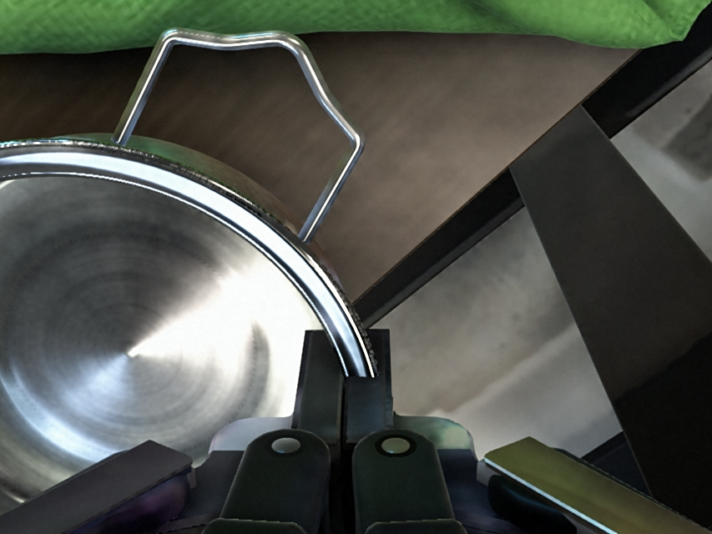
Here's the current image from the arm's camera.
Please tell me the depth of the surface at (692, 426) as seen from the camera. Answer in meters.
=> approximately 0.407 m
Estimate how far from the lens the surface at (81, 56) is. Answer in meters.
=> approximately 0.199 m
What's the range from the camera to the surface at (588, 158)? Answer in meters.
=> approximately 0.707 m
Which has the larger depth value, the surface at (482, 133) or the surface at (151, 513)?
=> the surface at (482, 133)
